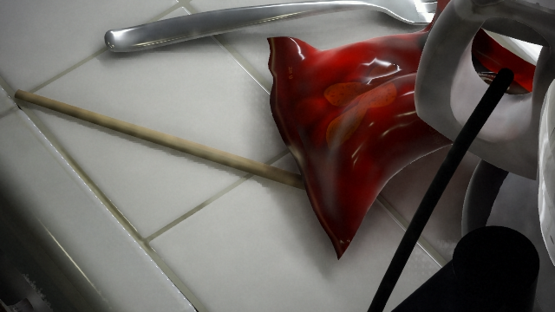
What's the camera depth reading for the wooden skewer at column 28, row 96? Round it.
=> About 0.92 m
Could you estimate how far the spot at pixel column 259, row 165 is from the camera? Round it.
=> About 0.89 m
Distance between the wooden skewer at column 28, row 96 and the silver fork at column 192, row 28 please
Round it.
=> About 0.09 m
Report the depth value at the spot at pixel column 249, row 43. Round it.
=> About 0.94 m
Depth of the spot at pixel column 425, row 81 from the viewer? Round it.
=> About 0.77 m
